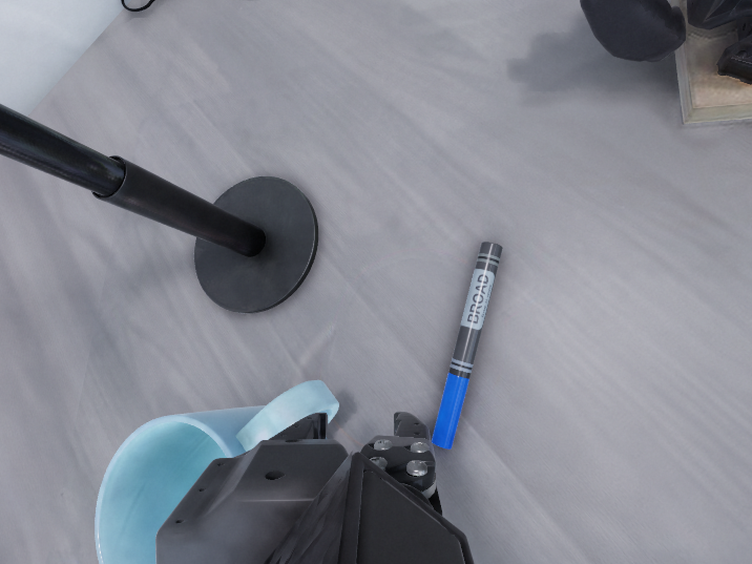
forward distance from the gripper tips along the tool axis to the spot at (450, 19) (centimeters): 18
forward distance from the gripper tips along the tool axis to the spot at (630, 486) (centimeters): 5
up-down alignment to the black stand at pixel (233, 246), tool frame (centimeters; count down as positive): -7
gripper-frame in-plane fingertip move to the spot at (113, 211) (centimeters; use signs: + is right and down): -26, -11
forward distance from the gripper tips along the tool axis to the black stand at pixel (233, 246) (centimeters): 15
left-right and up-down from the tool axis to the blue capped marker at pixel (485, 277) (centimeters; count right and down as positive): 8, -5
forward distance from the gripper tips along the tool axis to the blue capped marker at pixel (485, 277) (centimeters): 10
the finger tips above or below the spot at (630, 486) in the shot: above
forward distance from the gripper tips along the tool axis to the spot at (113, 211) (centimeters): 25
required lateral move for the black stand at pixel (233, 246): left
